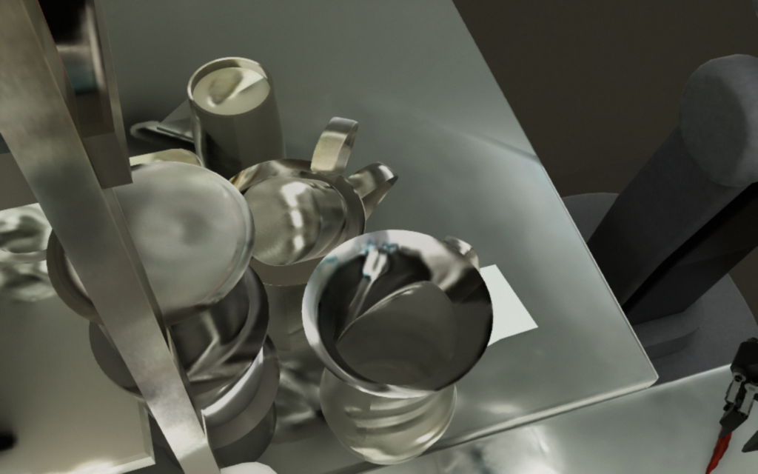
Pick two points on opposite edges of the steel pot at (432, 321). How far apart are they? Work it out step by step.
True size ≈ 12.5 cm
Edges: (321, 361), (492, 324)
Apparent size = √((492 - 321)² + (361 - 324)²) = 175 px
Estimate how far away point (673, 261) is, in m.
1.078
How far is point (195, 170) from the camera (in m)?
0.487
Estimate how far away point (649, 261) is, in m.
1.089
